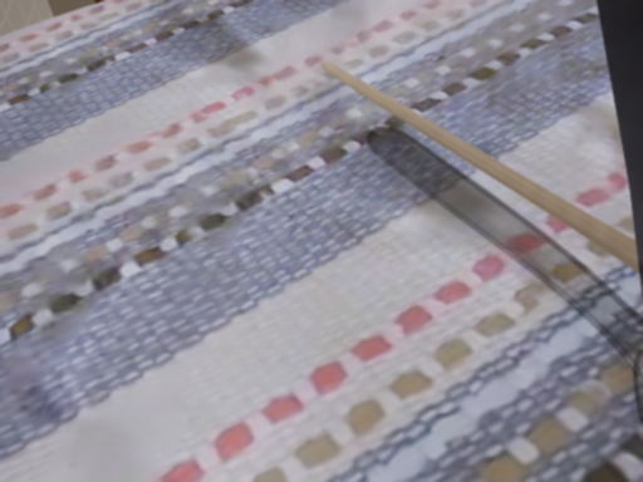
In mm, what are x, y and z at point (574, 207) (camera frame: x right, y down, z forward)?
(70, -9, 199)

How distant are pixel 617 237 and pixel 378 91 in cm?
10.5

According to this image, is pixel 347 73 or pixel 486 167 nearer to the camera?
pixel 486 167

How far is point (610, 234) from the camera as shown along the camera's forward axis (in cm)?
18.9

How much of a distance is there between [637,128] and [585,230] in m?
0.171

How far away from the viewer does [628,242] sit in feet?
0.611

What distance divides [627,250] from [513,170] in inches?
1.73

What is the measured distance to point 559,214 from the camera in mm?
200

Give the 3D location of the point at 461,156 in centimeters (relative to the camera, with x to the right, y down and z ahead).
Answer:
(4.4, -2.7, 22.7)

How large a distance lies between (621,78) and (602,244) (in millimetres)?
169

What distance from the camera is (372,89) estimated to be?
0.853 ft

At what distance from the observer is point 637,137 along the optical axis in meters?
0.032

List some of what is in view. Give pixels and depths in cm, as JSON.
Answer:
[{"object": "clear plastic spoon", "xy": [598, 296], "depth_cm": 16.7}]

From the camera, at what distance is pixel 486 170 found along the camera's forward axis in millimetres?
219

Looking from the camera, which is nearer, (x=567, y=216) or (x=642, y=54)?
(x=642, y=54)

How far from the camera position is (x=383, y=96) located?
0.256m

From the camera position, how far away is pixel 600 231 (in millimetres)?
191

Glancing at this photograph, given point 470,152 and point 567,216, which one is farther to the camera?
point 470,152
